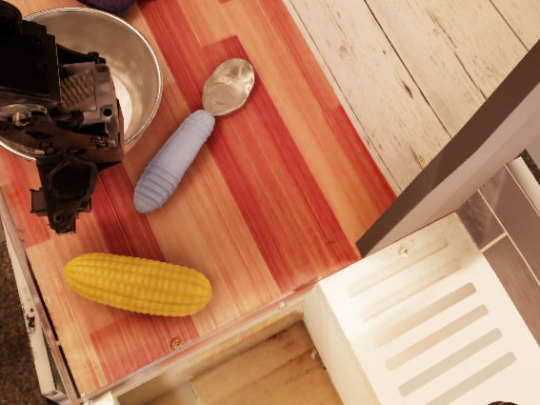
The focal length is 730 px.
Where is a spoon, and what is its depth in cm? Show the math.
Location: (168, 173)
Edge pixels: (134, 206), (248, 62)
Span in the image = √((248 − 134)² + (206 − 62)²) = 184 px
Actual span ≈ 13.5 cm
Distance from the camera = focal length × actual span / span in the image = 730 × 13.5 / 184 = 53.6 cm
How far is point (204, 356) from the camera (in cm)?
52.9
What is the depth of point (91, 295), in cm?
44.1
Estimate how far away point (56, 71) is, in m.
0.310
